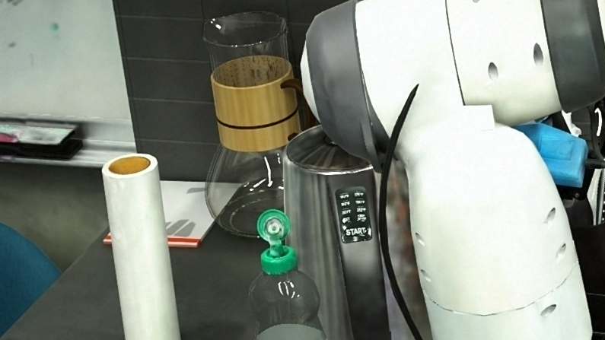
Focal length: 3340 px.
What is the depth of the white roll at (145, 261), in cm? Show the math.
Actual span ≈ 5.2 cm
Opposite edges: (115, 265), (169, 258)
Span in the image = sqrt((169 - 115)^2 + (265 - 258)^2) = 54 px
Distance from the camera = focal length * actual span / span in the image = 3340 * 5.2 / 54 = 321.6 cm
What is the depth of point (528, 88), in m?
2.271
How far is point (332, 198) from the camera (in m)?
2.976
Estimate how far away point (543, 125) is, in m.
2.791
